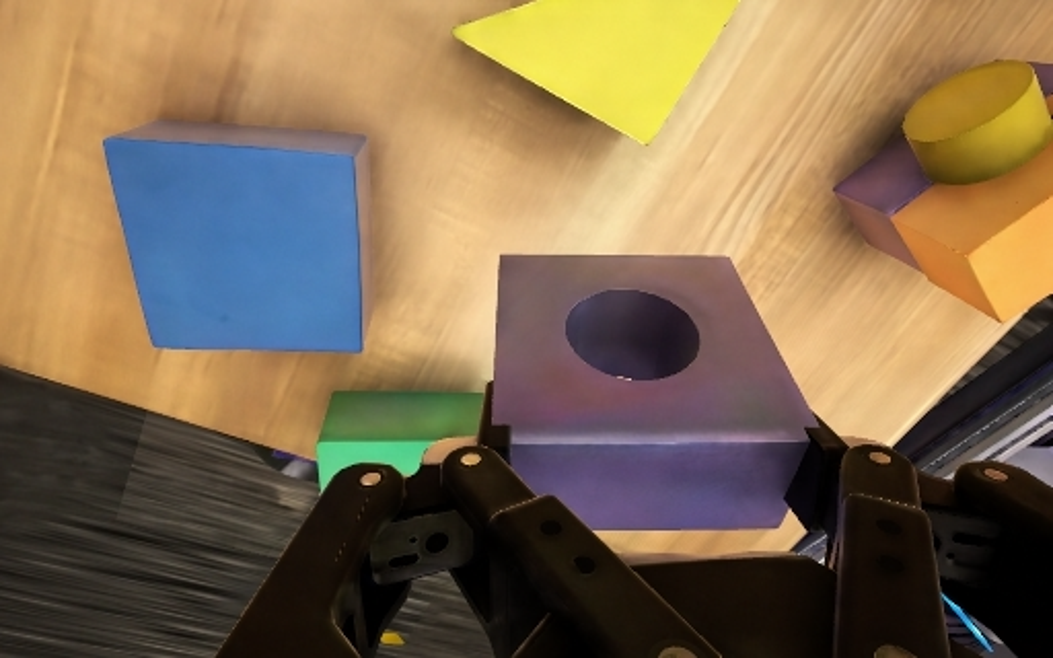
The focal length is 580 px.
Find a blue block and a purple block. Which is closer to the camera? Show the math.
Blue block: pixel (247, 268), depth ≈ 20.1 cm
Purple block: pixel (716, 371), depth ≈ 14.6 cm
Comparison: 14.6 < 20.1
Closer: purple block
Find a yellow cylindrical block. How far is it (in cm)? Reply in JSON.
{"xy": [973, 107], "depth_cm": 19.8}
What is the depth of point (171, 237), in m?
0.193
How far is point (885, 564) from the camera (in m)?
0.082
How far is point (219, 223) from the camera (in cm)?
19.2
